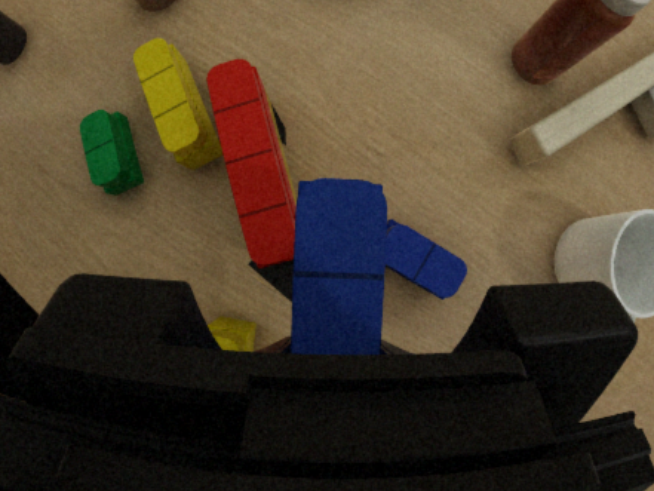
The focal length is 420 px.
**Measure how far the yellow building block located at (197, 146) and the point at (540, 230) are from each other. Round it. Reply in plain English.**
approx 28 centimetres

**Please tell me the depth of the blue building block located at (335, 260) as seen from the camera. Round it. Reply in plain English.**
I'd say 13 centimetres.

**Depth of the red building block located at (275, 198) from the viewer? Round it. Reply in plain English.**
The camera is 23 centimetres from the red building block located at (275, 198).

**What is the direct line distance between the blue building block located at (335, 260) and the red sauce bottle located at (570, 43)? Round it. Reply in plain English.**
Roughly 25 centimetres in a straight line.

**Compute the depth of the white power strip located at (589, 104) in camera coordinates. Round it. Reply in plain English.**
It's about 28 centimetres away.

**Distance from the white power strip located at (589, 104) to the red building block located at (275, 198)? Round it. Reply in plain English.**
roughly 26 centimetres

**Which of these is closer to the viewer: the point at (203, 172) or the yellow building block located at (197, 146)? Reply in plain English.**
Should be the yellow building block located at (197, 146).

